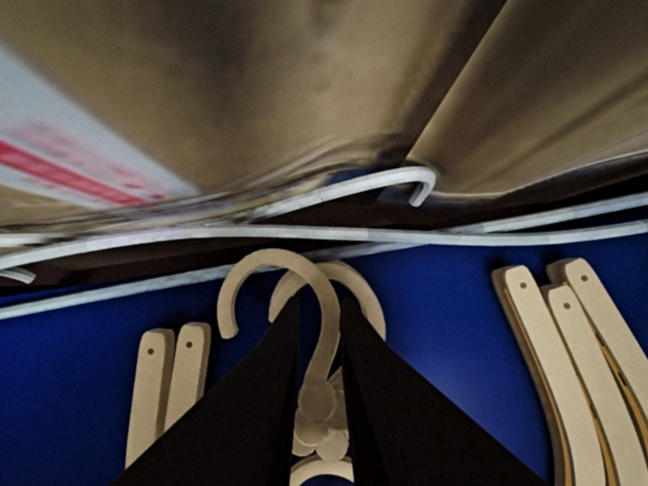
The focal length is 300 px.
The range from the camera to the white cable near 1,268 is 11 cm.
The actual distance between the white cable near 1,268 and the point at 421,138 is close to 17 cm.
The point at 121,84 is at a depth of 6 cm.
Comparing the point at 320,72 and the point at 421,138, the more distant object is the point at 421,138.
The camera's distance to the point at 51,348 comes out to 13 cm.
